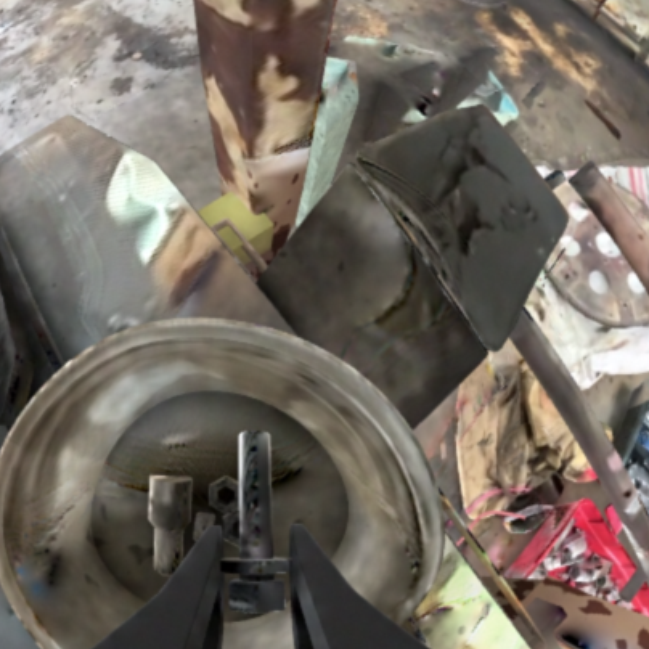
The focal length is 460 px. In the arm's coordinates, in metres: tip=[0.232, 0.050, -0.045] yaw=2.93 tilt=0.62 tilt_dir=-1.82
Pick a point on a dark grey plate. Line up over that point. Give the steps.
Dark grey plate: pixel (386, 333)
Spot straight below the gripper: (253, 523)
Error right in the picture: about 0.060 m
Error up in the picture: about 0.073 m
Picture right, in the arm's axes = (cos(yaw), sin(yaw)) = (cos(2.93), sin(2.93)) = (-0.978, 0.210)
Picture up, in the arm's axes = (-sin(yaw), cos(yaw)) = (-0.210, -0.978)
Move = error right * picture right + error up * picture up = 0.060 * (-0.978, 0.210) + 0.073 * (-0.210, -0.978) = (-0.074, -0.059) m
New position = tip + move = (0.232, 0.050) + (-0.074, -0.059) = (0.158, -0.009) m
Length of the move = sqrt((-0.074)^2 + (-0.059)^2) = 0.095 m
Lined up before moving (within 0.02 m)? 0.095 >= 0.02, so no
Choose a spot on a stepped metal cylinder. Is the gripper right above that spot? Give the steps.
Stepped metal cylinder: pixel (177, 493)
Spot straight below the gripper: (253, 523)
Error right in the picture: about -0.024 m
Error up in the picture: about 0.010 m
Picture right, in the arm's axes = (cos(yaw), sin(yaw)) = (cos(2.93), sin(2.93)) = (-0.978, 0.210)
Picture up, in the arm's axes = (-sin(yaw), cos(yaw)) = (-0.210, -0.978)
Move = error right * picture right + error up * picture up = -0.024 * (-0.978, 0.210) + 0.010 * (-0.210, -0.978) = (0.021, -0.015) m
New position = tip + move = (0.232, 0.050) + (0.021, -0.015) = (0.253, 0.035) m
Length of the move = sqrt(0.021^2 + (-0.015)^2) = 0.026 m
Lined up (within 0.02 m)? 0.026 >= 0.02, so no
